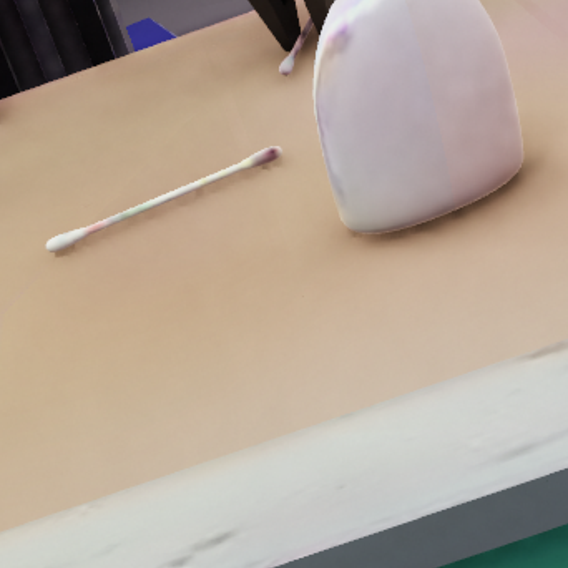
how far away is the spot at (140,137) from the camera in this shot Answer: About 482 mm from the camera.
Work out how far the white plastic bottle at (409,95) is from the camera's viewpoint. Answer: Its depth is about 345 mm.
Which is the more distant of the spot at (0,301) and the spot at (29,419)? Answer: It would be the spot at (0,301).
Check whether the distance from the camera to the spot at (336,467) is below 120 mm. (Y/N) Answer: N
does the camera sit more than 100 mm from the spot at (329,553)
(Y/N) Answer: Y
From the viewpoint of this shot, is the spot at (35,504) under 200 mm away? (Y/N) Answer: N
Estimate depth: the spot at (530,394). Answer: Estimated at 285 mm.
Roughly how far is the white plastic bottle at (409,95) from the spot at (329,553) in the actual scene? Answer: Close to 124 mm.
